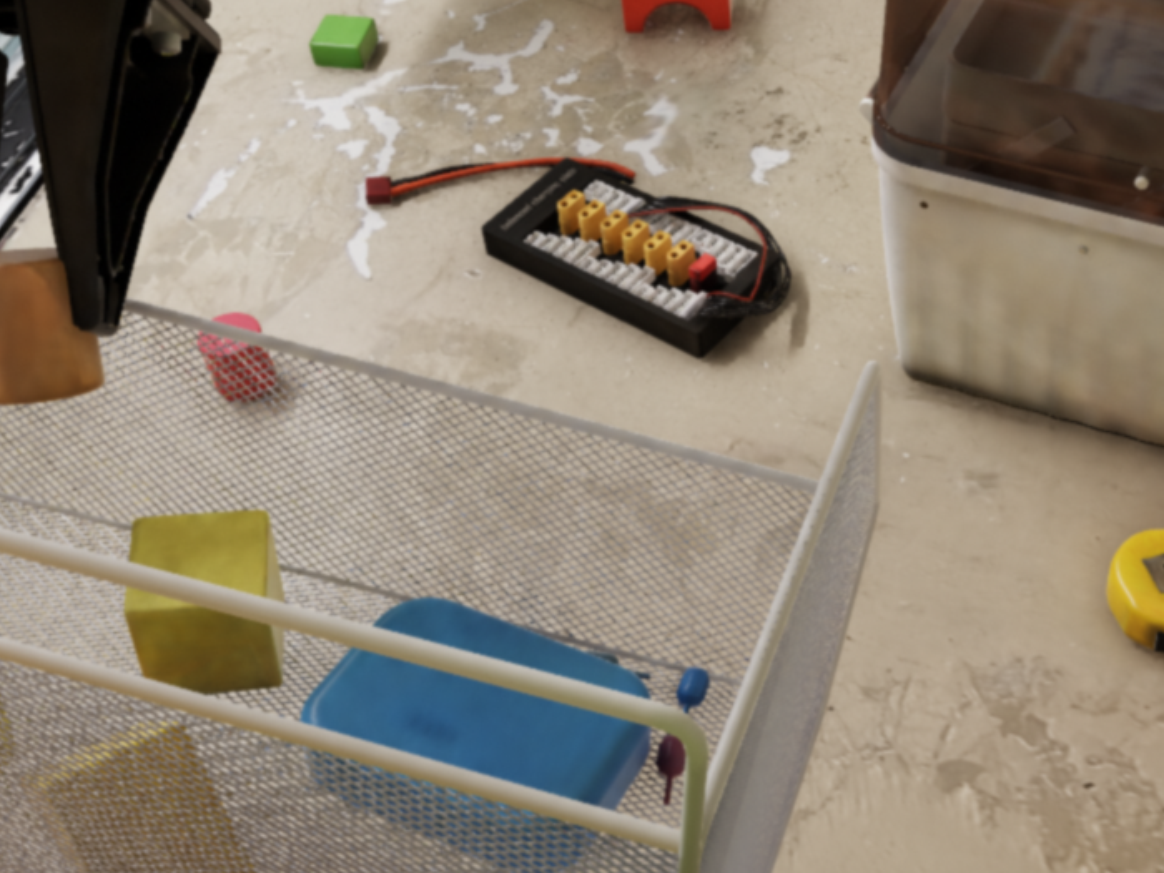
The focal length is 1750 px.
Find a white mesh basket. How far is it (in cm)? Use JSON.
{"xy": [825, 577], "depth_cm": 33.4}
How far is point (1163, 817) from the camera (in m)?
0.666
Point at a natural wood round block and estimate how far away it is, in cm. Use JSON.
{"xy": [9, 313], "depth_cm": 36.6}
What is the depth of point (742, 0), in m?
1.009
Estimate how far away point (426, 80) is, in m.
0.976
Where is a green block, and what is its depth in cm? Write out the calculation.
Position in the image: (360, 40)
Endpoints: (311, 39), (377, 44)
Span in the image = √((377 - 311)² + (44 - 39)²) = 66 px
Actual span ≈ 3.7 cm
Distance from the camera = focal length · actual span / span in the image = 1750 · 3.7 / 66 = 98.1 cm
